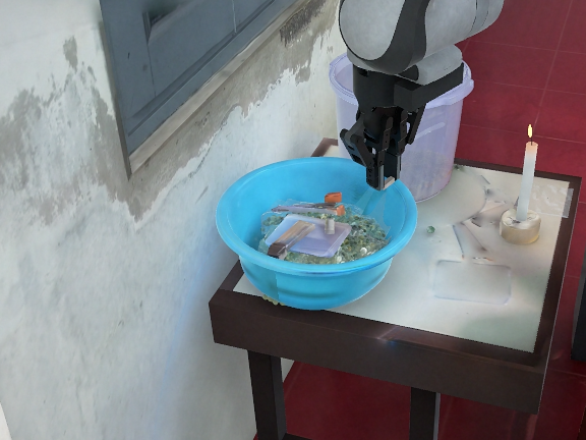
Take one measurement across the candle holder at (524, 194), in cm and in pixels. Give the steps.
Physical size ≈ 14.2 cm
Opposite edges: (516, 243), (533, 141)
Apparent size = √((533 - 516)² + (243 - 141)²) = 103 px
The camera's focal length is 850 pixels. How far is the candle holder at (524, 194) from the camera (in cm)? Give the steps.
Distance from the camera = focal length · physical size / apparent size = 850 · 14.2 / 103 = 117.2 cm
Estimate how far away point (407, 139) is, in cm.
104.9
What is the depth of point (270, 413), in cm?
121.4
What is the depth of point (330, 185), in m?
1.159
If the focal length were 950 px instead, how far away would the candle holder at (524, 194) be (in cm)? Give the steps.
Distance from the camera = focal length · physical size / apparent size = 950 · 14.2 / 103 = 131.0 cm
